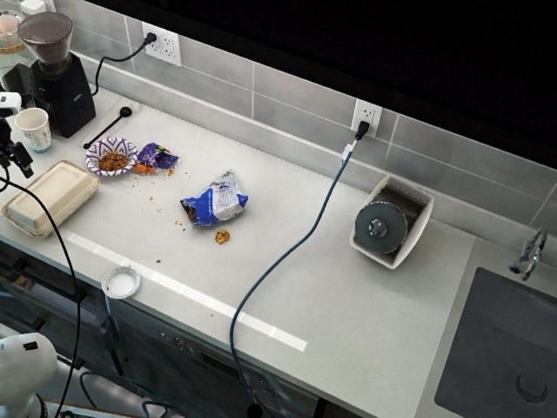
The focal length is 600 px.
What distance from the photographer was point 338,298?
4.936 ft

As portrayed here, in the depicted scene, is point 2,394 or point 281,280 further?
point 281,280

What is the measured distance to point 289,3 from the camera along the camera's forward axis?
1139 millimetres

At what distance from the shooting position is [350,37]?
1086mm

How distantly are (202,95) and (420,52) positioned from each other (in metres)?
0.839

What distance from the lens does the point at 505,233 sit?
1591 millimetres

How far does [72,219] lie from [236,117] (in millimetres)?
539

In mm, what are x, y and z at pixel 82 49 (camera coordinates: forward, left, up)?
(1854, 608, 495)

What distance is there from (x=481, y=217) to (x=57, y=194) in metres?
1.119

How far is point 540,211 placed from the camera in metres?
1.495

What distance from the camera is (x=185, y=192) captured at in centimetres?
168.5

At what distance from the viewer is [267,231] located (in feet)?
5.312

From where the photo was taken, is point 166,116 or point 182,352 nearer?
point 182,352

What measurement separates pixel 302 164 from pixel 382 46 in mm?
711

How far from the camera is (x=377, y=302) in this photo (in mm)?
1503

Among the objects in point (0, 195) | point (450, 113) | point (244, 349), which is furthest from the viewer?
point (0, 195)

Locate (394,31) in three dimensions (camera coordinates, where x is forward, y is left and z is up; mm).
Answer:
(1103, -214, 326)
